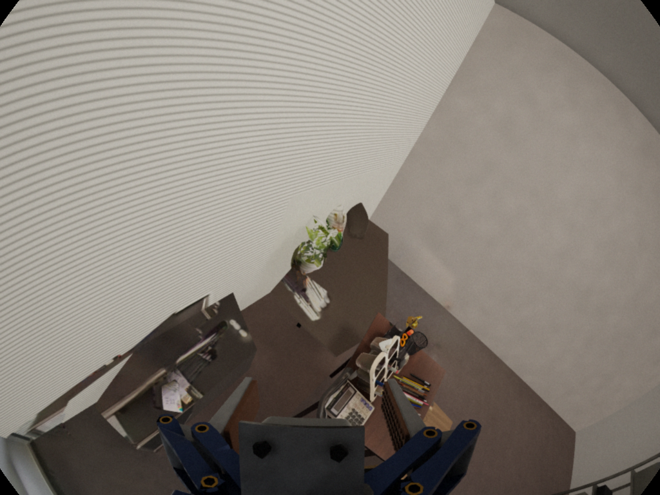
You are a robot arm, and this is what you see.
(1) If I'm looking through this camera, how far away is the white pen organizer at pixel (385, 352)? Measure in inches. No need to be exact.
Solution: ~37in
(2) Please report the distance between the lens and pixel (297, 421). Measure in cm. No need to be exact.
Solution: ~6cm
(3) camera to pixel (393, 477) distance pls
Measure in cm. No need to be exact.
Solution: ~7cm
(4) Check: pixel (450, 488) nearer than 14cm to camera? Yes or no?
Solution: yes
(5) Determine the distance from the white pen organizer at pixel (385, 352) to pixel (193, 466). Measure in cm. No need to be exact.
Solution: ~95cm
